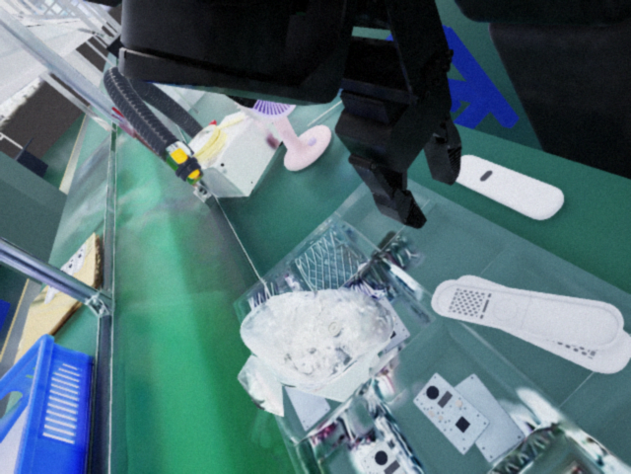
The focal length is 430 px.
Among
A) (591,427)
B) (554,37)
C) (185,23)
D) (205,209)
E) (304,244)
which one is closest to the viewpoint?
(185,23)

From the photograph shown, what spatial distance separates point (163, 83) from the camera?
7.28 inches

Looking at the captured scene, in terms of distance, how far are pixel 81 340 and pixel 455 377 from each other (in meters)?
0.895

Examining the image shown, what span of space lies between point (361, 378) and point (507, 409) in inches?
4.94

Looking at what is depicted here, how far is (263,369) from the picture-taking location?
1.517 feet

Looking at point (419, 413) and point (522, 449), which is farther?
point (419, 413)

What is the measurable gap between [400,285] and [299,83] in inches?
11.95

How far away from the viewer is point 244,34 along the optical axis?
0.603ft

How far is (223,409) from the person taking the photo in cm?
60.4

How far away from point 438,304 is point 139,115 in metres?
0.466

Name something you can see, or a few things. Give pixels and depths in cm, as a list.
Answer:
- blue plastic basket (48,459): 63.3 cm
- white box (239,154): 86.4 cm
- upturned circuit board (492,444): 33.5 cm
- case (565,328): 32.8 cm

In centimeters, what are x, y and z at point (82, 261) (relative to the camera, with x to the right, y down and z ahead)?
(-68.6, 7.1, 126.9)

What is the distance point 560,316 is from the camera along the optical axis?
335 millimetres

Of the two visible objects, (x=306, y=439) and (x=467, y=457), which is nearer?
(x=467, y=457)

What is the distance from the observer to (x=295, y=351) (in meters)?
0.475

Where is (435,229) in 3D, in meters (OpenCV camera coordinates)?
(0.142, -0.009, 0.512)

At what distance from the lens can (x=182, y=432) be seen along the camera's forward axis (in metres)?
0.631

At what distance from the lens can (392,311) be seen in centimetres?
47.6
